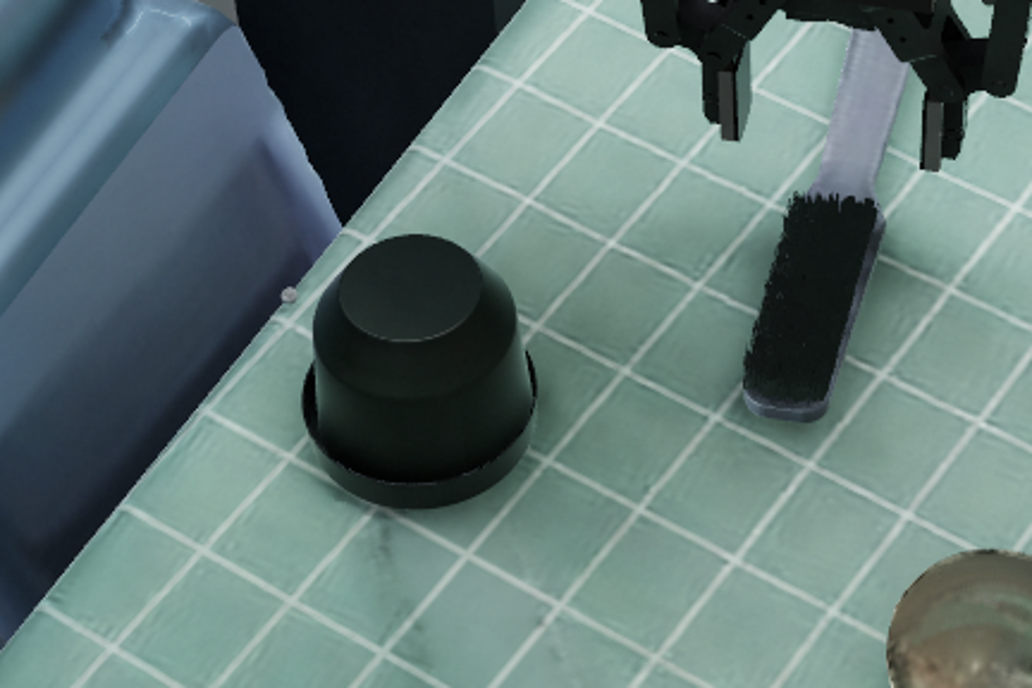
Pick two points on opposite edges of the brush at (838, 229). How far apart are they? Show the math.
True size ≈ 3.7 cm
Opposite edges: (788, 213), (883, 243)
Size in pixels = √((883 − 788)² + (243 − 213)²) = 100 px
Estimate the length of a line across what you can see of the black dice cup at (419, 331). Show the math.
True size ≈ 8.5 cm
Opposite edges: (412, 234), (430, 482)
Size in pixels = √((430 − 412)² + (482 − 234)²) = 249 px
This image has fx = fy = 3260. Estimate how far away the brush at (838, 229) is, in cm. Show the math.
Distance from the camera = focal length × true size ÷ size in pixels = 3260 × 3.7 ÷ 100 = 120.6 cm
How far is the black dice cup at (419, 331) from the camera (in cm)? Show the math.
Distance from the camera = focal length × true size ÷ size in pixels = 3260 × 8.5 ÷ 249 = 111.3 cm
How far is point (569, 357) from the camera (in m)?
1.170
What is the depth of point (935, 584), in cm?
103.9
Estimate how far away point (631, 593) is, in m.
1.096
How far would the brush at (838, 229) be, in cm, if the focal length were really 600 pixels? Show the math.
Distance from the camera = focal length × true size ÷ size in pixels = 600 × 3.7 ÷ 100 = 22.2 cm
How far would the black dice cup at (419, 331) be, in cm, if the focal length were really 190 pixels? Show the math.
Distance from the camera = focal length × true size ÷ size in pixels = 190 × 8.5 ÷ 249 = 6.5 cm
